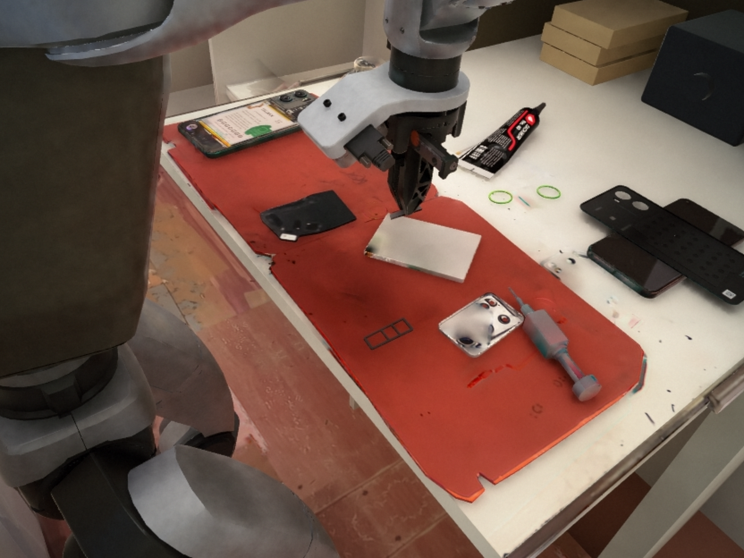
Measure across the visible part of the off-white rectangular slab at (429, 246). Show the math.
Actual size ≈ 8.8 cm
Edges: (375, 231), (472, 259)
Size in the image = √((472 − 375)² + (259 − 231)²) = 101 px
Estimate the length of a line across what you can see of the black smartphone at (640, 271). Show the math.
Actual size ≈ 7.4 cm
Edges: (594, 242), (668, 289)
Size in the image = √((668 − 594)² + (289 − 242)²) = 88 px
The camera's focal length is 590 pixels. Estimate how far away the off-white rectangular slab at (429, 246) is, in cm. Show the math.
Depth = focal length × actual size / size in the image = 590 × 8.8 / 101 = 51.4 cm
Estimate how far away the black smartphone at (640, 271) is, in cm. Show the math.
Depth = focal length × actual size / size in the image = 590 × 7.4 / 88 = 49.6 cm
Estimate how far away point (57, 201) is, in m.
0.272
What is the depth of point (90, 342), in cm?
36.0
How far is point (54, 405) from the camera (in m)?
0.407
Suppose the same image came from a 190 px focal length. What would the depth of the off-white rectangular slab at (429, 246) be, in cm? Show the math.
Depth = focal length × actual size / size in the image = 190 × 8.8 / 101 = 16.6 cm
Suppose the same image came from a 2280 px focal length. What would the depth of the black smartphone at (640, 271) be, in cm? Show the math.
Depth = focal length × actual size / size in the image = 2280 × 7.4 / 88 = 191.7 cm
